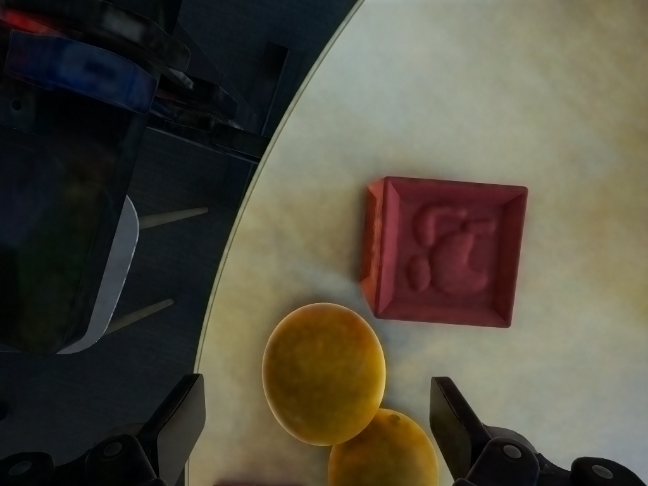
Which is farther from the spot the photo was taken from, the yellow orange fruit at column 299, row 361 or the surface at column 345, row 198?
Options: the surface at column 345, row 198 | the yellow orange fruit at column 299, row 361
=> the surface at column 345, row 198
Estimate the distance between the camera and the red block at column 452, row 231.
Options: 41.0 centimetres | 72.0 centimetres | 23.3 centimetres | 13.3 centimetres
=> 13.3 centimetres
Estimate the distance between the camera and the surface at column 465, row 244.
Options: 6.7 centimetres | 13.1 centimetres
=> 13.1 centimetres
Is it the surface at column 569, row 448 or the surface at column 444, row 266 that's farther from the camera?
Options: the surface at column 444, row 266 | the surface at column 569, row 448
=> the surface at column 569, row 448
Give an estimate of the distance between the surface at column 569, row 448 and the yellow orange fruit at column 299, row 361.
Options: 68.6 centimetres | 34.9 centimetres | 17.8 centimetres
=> 17.8 centimetres
